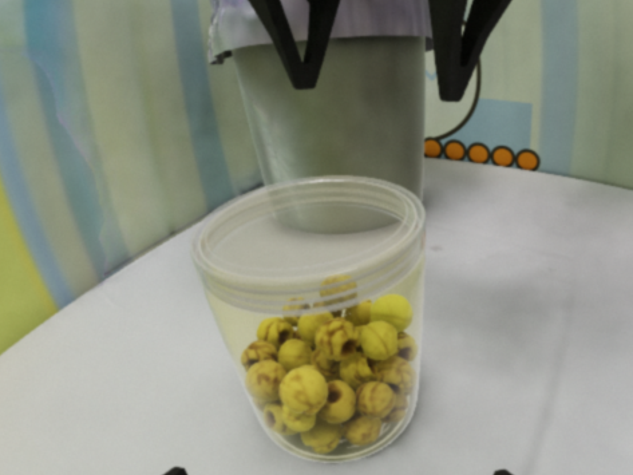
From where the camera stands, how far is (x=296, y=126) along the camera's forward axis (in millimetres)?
336

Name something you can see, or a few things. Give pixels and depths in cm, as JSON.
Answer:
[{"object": "clear plastic container", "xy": [288, 254], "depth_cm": 12.1}]

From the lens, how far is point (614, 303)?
0.222 metres

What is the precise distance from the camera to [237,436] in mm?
185

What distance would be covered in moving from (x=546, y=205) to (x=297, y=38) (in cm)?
35.9

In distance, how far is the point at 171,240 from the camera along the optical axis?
0.444 m

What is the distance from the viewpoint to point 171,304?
0.315m

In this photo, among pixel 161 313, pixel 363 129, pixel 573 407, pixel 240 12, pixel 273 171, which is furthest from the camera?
pixel 273 171

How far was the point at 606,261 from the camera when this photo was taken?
0.892 feet

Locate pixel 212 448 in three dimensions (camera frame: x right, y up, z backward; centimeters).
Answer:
(-6.3, -12.1, -17.8)

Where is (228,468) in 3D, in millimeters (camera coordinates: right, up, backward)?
(-51, -126, -165)

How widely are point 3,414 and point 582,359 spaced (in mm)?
456

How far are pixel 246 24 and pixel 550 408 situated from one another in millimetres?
362

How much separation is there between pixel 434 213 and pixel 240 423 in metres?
0.319

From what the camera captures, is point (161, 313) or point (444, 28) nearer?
point (444, 28)

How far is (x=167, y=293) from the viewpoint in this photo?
0.332 metres

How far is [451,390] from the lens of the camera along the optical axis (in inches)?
7.57

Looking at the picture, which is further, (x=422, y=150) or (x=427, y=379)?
(x=422, y=150)
